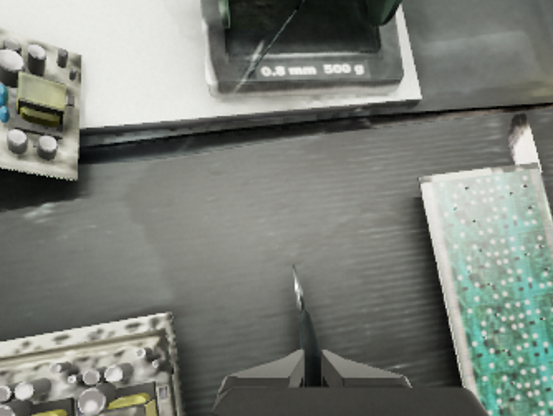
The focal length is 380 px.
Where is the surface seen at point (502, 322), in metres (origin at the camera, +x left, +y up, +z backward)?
(-0.116, -0.059, -0.177)

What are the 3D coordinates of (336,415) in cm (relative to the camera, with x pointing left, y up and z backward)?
(-1.6, -5.2, -8.7)

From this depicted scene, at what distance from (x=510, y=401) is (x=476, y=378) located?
0.068 ft

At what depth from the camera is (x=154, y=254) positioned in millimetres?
205

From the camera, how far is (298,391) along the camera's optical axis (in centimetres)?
9.4

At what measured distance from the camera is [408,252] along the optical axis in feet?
0.677

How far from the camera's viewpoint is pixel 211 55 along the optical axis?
21.7 centimetres

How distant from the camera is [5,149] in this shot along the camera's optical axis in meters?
0.191

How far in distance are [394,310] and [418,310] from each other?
0.043 feet

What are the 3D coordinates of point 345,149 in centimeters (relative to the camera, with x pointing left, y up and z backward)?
(-4.1, 3.0, -22.5)

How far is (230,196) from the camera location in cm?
21.5

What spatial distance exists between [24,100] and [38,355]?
0.363 ft

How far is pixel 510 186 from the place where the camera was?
0.200 m

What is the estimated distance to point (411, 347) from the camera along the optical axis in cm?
19.0

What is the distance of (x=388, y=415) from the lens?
0.085 meters
